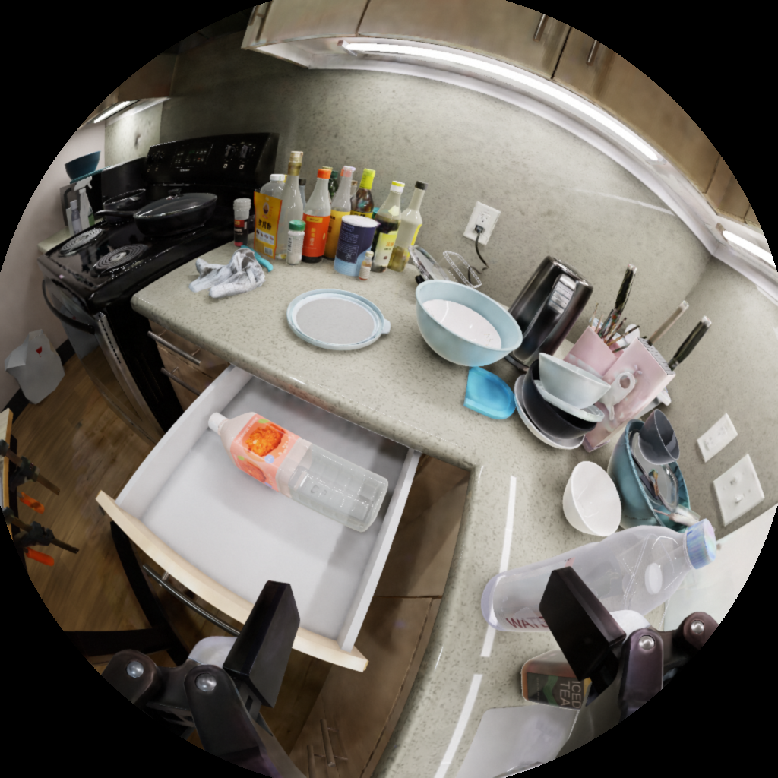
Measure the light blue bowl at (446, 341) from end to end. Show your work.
Actual size ≈ 18.3 cm
Endpoints: (415, 297), (509, 353)
Size in the image = sqrt((509 - 415)^2 + (353 - 297)^2) = 109 px
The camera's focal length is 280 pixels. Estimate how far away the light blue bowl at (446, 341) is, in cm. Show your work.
Depth = focal length * actual size / size in the image = 280 * 18.3 / 109 = 47.0 cm
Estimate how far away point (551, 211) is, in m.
0.563
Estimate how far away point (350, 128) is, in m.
0.550
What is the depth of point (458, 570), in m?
0.280
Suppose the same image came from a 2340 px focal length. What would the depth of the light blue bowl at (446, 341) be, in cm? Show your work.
Depth = focal length * actual size / size in the image = 2340 * 18.3 / 109 = 392.9 cm
